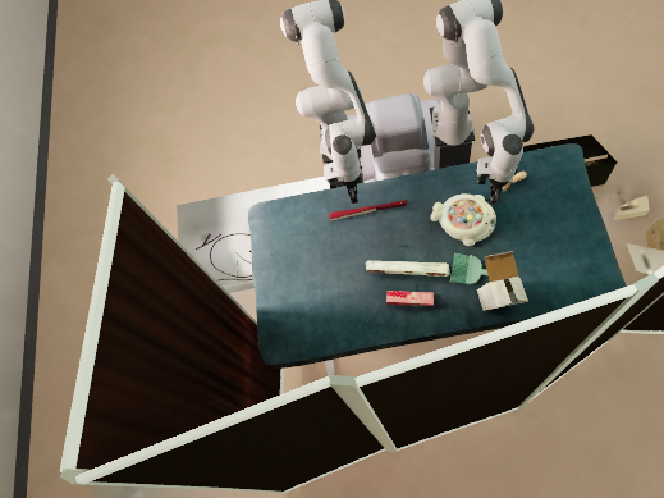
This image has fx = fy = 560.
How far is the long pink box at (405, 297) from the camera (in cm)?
215.7
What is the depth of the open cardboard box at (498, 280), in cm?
211.9
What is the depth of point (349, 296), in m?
2.224
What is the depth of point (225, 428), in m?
1.121
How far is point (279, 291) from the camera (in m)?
2.260
